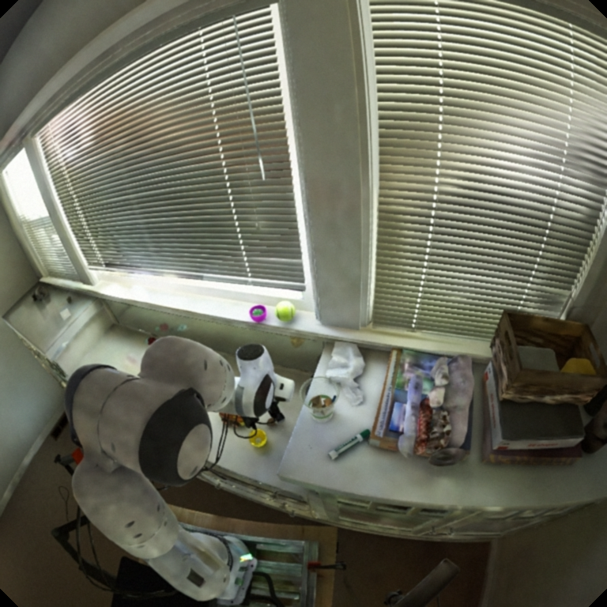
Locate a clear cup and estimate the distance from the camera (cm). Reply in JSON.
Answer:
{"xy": [319, 385], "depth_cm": 70.0}

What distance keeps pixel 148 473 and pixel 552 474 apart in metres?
0.874

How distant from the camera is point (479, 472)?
20.48 inches

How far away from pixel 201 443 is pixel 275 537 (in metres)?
0.662

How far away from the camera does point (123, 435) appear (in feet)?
0.762

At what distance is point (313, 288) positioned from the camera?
32.21 inches

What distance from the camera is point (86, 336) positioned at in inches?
50.10

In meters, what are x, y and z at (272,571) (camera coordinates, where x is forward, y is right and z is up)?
(0.538, -0.085, -0.730)

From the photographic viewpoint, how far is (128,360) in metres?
1.221

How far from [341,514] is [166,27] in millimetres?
1755

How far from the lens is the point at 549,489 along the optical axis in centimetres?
41.9

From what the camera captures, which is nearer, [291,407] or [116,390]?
[116,390]

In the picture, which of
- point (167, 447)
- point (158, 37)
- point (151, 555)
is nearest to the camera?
point (167, 447)

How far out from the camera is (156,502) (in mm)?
271

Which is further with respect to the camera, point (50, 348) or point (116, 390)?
point (50, 348)

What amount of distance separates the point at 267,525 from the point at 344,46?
1197 mm

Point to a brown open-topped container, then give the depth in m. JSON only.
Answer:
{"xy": [561, 332], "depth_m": 0.552}

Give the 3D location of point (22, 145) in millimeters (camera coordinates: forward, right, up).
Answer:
(752, -1368, 771)

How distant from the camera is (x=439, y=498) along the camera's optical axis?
19.59 inches
